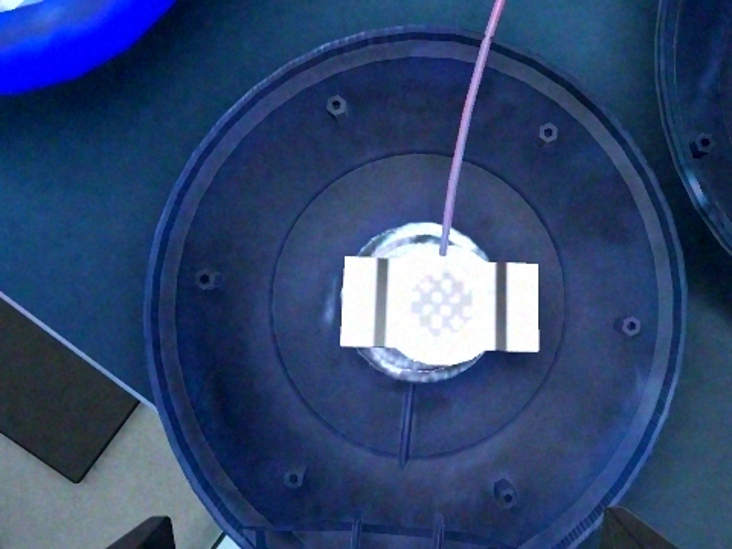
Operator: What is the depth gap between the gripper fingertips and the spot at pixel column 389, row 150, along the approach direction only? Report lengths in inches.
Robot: 2.5in from the fingertips.
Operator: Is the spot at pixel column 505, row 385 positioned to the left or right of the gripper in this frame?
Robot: Right, I think.
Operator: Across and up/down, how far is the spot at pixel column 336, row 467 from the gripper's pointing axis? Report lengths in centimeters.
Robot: Go 1.2cm to the left and 1.2cm down.
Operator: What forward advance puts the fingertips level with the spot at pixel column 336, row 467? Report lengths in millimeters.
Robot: About 34mm along the axis.
